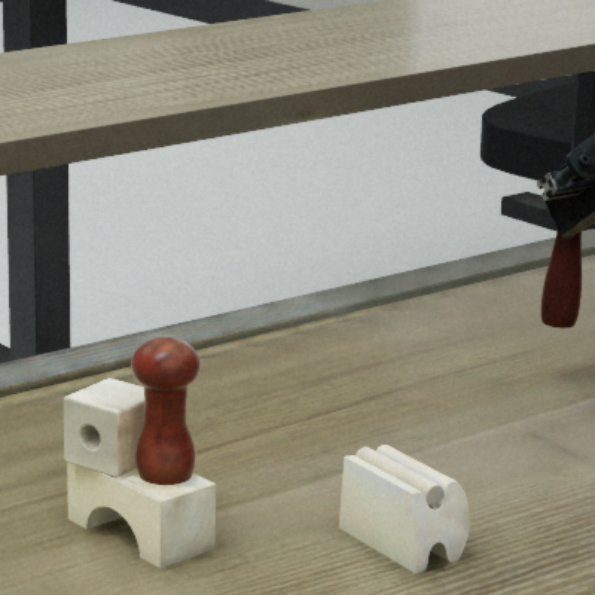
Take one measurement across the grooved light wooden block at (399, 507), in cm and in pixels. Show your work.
Real size: about 5.7 cm
Endpoints: (342, 477), (465, 543)
Apparent size = sqrt((465 - 342)^2 + (543 - 477)^2) = 140 px
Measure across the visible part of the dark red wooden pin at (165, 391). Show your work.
Real size: about 6.0 cm
Endpoints: (165, 338), (165, 484)
Apparent size = 484 - 338 = 146 px
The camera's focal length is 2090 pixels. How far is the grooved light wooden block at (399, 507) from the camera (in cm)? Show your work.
Distance = focal length * real size / apparent size = 2090 * 5.7 / 140 = 85.1 cm
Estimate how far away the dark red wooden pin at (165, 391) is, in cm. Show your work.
Distance = focal length * real size / apparent size = 2090 * 6.0 / 146 = 85.9 cm
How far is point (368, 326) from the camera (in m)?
1.129
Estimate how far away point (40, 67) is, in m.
1.131
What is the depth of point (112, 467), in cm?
85.4
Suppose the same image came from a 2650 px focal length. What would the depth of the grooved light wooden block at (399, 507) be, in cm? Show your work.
Distance = focal length * real size / apparent size = 2650 * 5.7 / 140 = 107.9 cm
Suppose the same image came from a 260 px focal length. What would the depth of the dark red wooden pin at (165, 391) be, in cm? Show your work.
Distance = focal length * real size / apparent size = 260 * 6.0 / 146 = 10.7 cm
